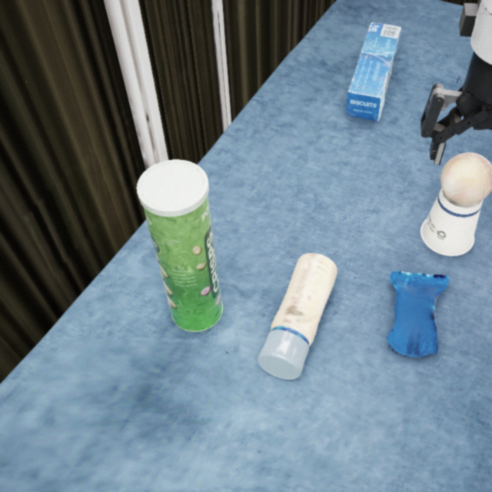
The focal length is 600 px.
What's the distance from my viewpoint to the blue cookie box seen at column 380, row 37? No need to be exact. Reply in plain English. Answer: 105 centimeters or so.
Would the cylinder seen at column 300, row 309 make it through a 6 centimeters-wide passage? Answer: Yes.
Need the closer of the green can seen at column 194, row 241 and the ball seen at column 470, row 181 to the camera. Reply in plain English. Answer: The green can, I think.
